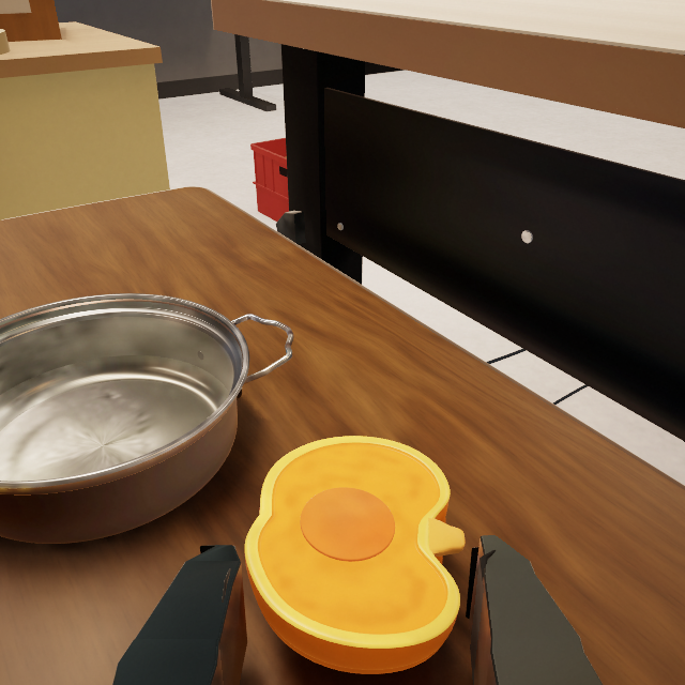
[request] Is the silver metal pot at pixel (148, 441) located more distant from the camera compared to the orange toy pumpkin at pixel (373, 608)?
[reply] yep
[request] Please tell me the depth of pixel (450, 663) as seen from the camera. (Unit: centimeters) A rough figure will do.
[reply] about 15cm
[request] In this image, which is closer: pixel (4, 9) or pixel (653, 487)?
[reply] pixel (653, 487)
[request] Next: pixel (556, 510) or pixel (301, 584), which is closer to the camera?
[reply] pixel (301, 584)
[request] Estimate the true distance between pixel (309, 358) and the orange toy pumpkin at pixel (373, 608). (Unit: centimeters) A rough figure will do.
[reply] about 14cm
[request] Work out how far pixel (309, 358) is from the camera's viewpoint. (Unit: centimeters) A rough figure will do.
[reply] about 26cm
